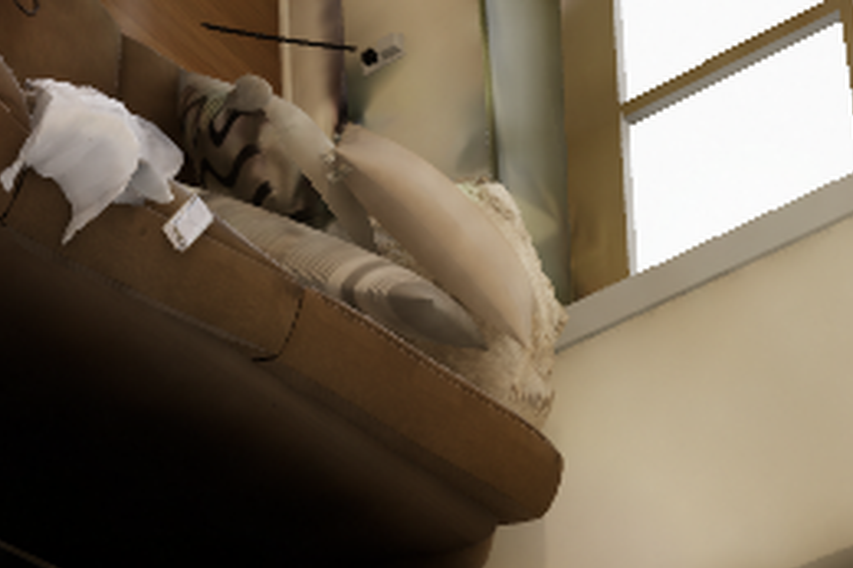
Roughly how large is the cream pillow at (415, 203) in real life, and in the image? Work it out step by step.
Real size ≈ 49.3 cm
Edge pixels: (338, 131), (534, 314)
Size in pixels = sqrt((534 - 338)^2 + (314 - 131)^2) = 268 px
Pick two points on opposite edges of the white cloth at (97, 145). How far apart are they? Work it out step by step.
Real size ≈ 18.5 cm
Edge pixels: (76, 229), (109, 98)
Size in pixels = sqrt((109 - 76)^2 + (229 - 98)^2) = 135 px
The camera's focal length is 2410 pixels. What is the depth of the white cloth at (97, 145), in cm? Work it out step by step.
Depth = focal length * real size / size in pixels = 2410 * 18.5 / 135 = 330.3 cm
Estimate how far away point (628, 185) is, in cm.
534.7
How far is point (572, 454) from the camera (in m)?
4.768
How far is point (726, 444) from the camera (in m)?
4.564
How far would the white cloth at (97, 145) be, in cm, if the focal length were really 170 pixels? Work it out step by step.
Depth = focal length * real size / size in pixels = 170 * 18.5 / 135 = 23.3 cm
